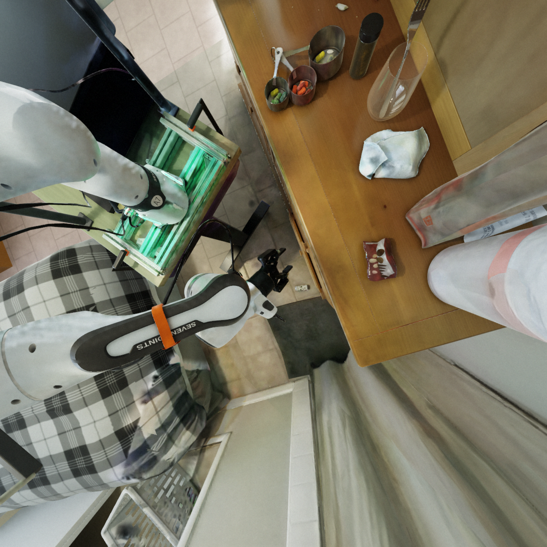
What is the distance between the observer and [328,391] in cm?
106.5

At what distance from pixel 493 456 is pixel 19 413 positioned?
6.614 ft

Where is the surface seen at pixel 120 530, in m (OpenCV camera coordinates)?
(-0.938, 1.576, 1.035)

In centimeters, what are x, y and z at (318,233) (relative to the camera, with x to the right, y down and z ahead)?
(12.6, -11.2, 47.2)

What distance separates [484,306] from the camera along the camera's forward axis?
0.30 metres

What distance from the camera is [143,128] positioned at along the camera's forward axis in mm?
630

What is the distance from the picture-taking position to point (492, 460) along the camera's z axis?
543 mm

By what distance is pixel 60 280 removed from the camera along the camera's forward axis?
2.654 feet

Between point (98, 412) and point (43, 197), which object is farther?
point (98, 412)

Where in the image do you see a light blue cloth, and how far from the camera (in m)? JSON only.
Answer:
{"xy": [410, 145], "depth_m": 0.396}

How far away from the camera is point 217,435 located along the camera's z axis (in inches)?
46.59

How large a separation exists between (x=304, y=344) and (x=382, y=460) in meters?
0.75

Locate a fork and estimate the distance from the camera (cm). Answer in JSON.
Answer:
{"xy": [413, 21], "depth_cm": 30.3}

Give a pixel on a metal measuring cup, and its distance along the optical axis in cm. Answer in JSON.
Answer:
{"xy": [327, 34], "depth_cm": 41.1}

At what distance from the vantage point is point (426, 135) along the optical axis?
41.5 centimetres

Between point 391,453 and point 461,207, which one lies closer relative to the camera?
point 461,207

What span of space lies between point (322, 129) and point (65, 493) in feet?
6.53

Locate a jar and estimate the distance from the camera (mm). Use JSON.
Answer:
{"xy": [356, 68], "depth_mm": 411}

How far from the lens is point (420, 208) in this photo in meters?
0.39

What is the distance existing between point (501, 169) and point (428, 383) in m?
1.05

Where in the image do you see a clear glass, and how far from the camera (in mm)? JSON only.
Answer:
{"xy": [387, 101], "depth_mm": 365}

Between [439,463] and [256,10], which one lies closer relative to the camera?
[256,10]
